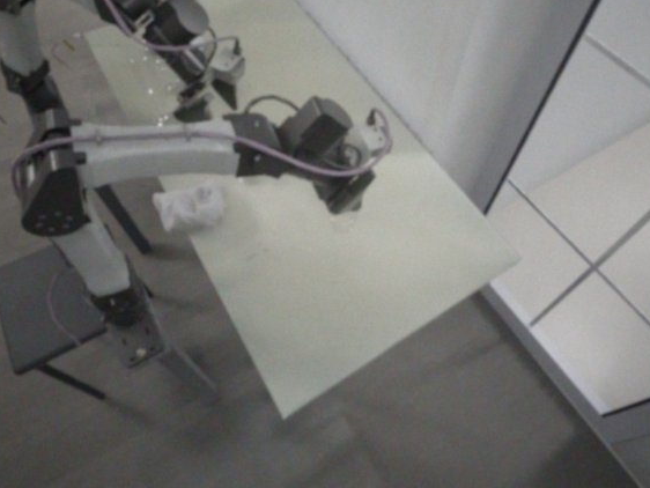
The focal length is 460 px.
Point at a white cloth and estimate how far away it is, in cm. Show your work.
Location: (191, 200)
Endpoints: (160, 216), (221, 199)
Span in the image = √((221 − 160)² + (216 − 199)²) = 63 px
Real span ≈ 13.8 cm
Distance = focal length × real span ÷ span in the image = 460 × 13.8 ÷ 63 = 100.8 cm
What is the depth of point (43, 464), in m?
1.353
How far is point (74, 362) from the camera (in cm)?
151.1
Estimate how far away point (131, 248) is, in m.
1.745
